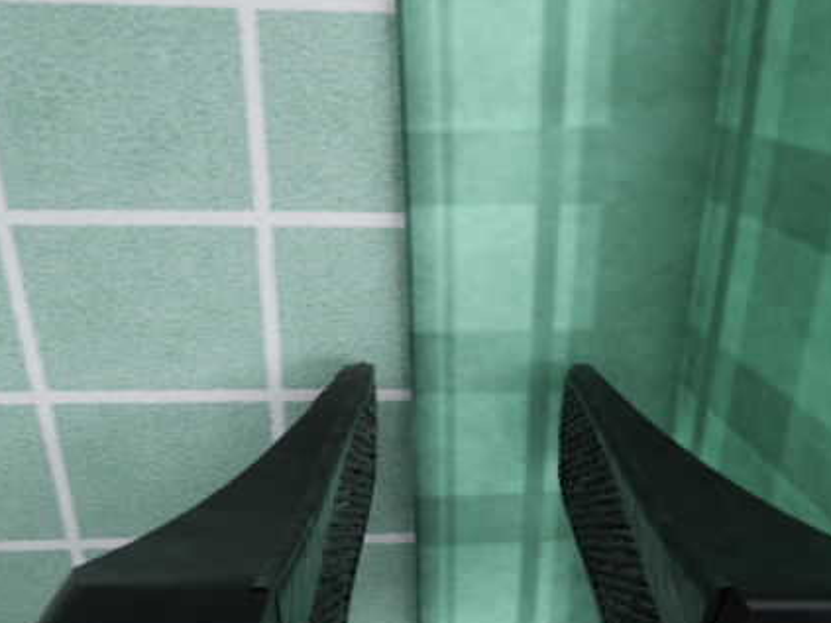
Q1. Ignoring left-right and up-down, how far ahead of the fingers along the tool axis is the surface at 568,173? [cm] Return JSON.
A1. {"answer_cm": 0.7}

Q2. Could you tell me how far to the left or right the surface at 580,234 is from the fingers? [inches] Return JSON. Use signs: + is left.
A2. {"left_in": -0.8}

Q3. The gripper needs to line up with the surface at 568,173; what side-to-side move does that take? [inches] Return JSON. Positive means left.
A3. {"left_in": -0.7}

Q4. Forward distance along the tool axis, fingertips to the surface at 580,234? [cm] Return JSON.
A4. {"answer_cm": 0.7}

